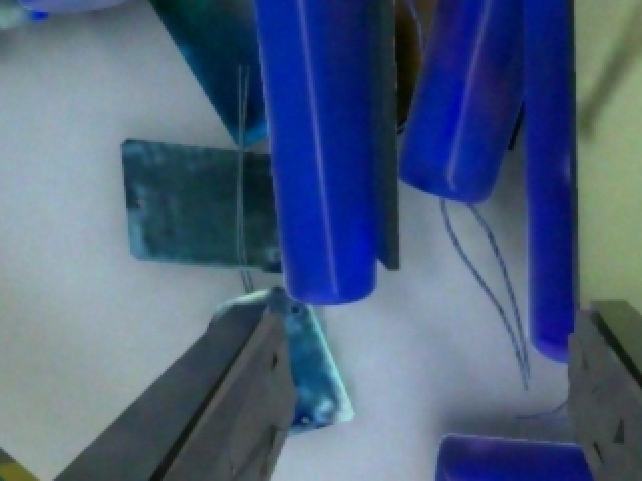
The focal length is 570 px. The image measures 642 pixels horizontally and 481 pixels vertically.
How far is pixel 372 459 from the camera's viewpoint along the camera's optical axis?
14.0cm

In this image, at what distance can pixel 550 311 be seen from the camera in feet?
0.28

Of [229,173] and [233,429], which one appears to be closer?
[233,429]

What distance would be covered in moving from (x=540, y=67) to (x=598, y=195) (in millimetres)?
19

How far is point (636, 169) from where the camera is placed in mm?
72

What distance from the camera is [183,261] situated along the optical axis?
12.9 cm

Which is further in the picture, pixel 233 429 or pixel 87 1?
pixel 87 1

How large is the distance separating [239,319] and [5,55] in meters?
0.09

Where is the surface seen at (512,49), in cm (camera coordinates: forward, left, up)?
(9.0, -3.0, 3.0)

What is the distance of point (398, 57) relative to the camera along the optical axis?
0.11 metres

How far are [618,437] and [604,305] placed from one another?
2.1 centimetres

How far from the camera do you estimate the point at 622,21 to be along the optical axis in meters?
0.07

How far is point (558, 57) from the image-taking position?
0.245 feet

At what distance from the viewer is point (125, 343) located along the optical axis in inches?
5.51

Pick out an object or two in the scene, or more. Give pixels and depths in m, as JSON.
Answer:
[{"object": "dark teal board", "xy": [163, 177], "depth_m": 0.124}]

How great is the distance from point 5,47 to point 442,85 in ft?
0.27

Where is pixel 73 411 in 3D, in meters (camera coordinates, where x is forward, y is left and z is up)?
(0.147, 0.058, -0.042)

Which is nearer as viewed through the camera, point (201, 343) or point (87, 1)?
point (201, 343)
